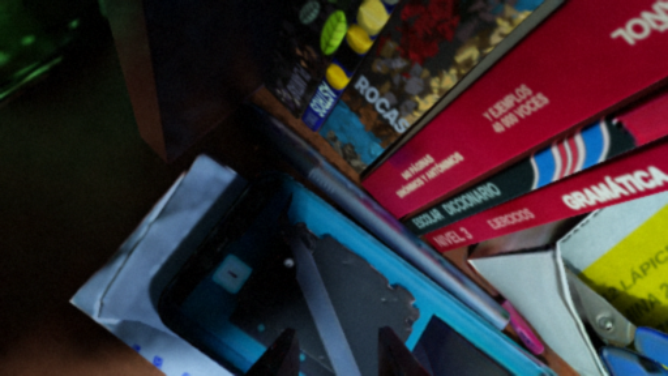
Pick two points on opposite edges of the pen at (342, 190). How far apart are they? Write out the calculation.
Real size ~ 14.8 cm
Endpoints: (240, 105), (505, 326)
Apparent size = sqrt((505 - 240)**2 + (326 - 105)**2) = 345 px
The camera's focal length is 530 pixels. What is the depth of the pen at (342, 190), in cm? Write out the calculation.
Depth = focal length * real size / apparent size = 530 * 14.8 / 345 = 22.7 cm
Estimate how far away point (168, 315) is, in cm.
20.2
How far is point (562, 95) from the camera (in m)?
0.12
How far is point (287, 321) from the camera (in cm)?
21.0
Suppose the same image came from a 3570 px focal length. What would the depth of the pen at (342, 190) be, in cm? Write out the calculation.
Depth = focal length * real size / apparent size = 3570 * 14.8 / 345 = 153.1 cm
